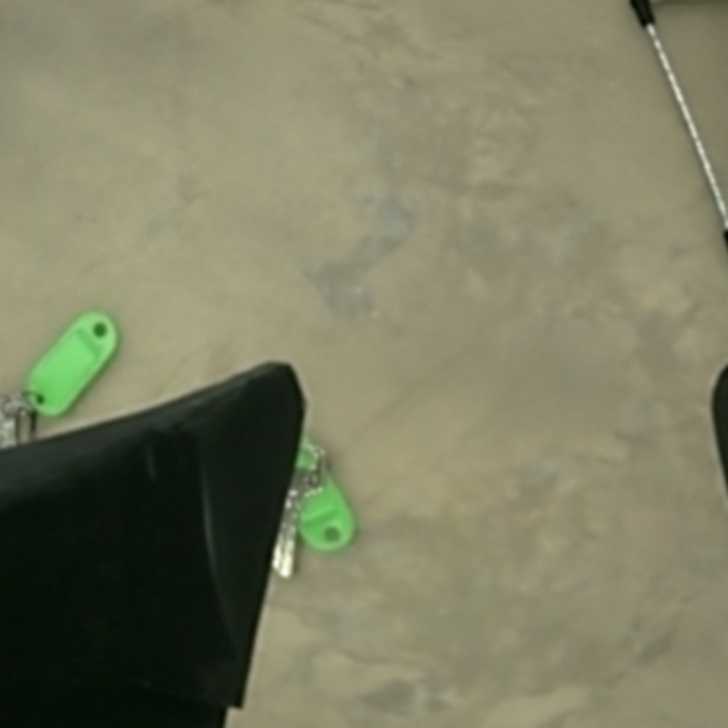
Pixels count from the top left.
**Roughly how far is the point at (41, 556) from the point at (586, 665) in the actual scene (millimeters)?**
Roughly 250 millimeters

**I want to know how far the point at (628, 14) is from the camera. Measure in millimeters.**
Roughly 280 millimeters

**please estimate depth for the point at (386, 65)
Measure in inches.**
Roughly 10.7 inches

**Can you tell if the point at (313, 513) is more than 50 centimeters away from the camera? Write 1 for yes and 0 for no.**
0

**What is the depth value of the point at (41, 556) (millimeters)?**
Roughly 54 millimeters

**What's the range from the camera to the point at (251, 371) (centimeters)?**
Roughly 10.7 centimeters

